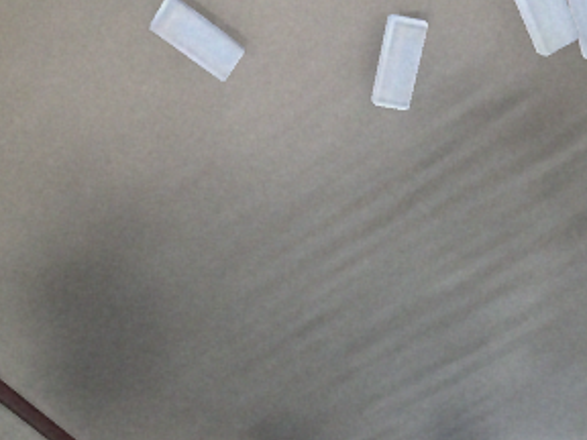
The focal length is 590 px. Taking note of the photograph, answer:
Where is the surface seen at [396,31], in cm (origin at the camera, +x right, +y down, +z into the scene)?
(1.4, -2.6, 8.1)

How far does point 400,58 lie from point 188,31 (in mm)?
30

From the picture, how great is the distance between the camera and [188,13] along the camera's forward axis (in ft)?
0.267

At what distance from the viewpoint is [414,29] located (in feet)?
0.264

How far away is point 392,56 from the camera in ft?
0.270

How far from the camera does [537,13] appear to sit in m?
0.078

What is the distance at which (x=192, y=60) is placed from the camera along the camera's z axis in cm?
8.4

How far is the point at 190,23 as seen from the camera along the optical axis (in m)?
0.082

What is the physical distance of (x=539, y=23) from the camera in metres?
0.079

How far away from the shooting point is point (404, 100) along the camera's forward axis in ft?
0.278

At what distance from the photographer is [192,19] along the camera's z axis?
3.22 inches

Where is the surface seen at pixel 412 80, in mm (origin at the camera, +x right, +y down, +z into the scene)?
(17, -20, 83)

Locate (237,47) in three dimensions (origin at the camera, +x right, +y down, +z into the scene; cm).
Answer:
(-0.8, -2.4, 8.3)
